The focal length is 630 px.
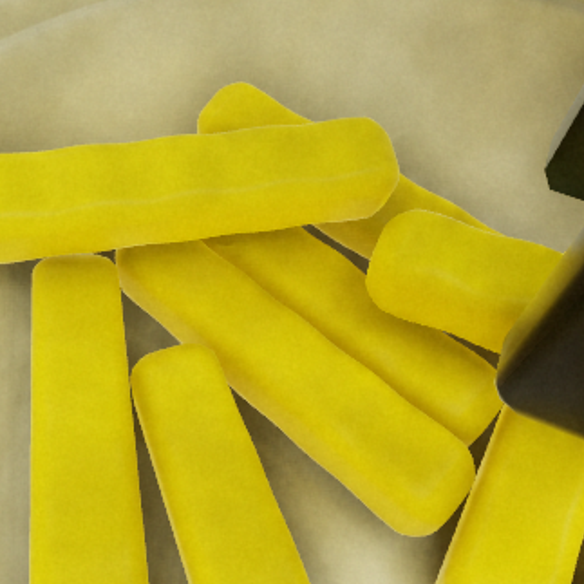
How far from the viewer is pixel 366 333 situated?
3.16 inches

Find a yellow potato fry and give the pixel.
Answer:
[532, 505]

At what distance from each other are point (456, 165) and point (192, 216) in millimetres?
54

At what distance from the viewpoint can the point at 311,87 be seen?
105 millimetres

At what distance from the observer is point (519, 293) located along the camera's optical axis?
71 millimetres

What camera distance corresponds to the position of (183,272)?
0.274 feet

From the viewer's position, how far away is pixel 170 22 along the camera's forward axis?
0.092 m

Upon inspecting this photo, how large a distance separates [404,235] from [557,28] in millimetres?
47

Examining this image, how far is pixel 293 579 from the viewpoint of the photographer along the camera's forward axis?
0.062 m

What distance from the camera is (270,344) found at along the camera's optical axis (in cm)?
7.8

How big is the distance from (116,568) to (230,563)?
0.036 feet

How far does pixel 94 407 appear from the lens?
6.7 cm

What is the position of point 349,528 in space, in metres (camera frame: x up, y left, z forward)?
(-0.029, -0.006, 0.078)

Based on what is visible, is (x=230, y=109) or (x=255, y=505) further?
(x=230, y=109)

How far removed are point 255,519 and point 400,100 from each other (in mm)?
73

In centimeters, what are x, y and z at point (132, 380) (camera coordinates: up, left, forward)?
(-1.1, 2.0, 7.4)
